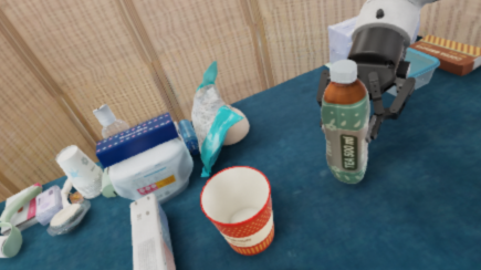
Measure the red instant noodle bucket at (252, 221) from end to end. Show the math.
Physical size ≈ 14.2 cm
Opposite edges: (216, 172), (272, 240)
Size in the image = √((272 − 216)² + (240 − 172)²) = 88 px
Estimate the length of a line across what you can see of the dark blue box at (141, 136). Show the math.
Physical size ≈ 15.8 cm
Opposite edges: (97, 156), (174, 123)
Size in the image = √((174 − 97)² + (156 − 123)²) = 84 px
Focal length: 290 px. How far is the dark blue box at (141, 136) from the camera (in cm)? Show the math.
Depth = focal length × physical size / size in the image = 290 × 15.8 / 84 = 54.5 cm
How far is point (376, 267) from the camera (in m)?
0.411
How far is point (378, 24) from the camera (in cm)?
43.9
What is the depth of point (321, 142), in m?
0.621
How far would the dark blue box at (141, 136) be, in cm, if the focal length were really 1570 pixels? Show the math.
Depth = focal length × physical size / size in the image = 1570 × 15.8 / 84 = 295.3 cm
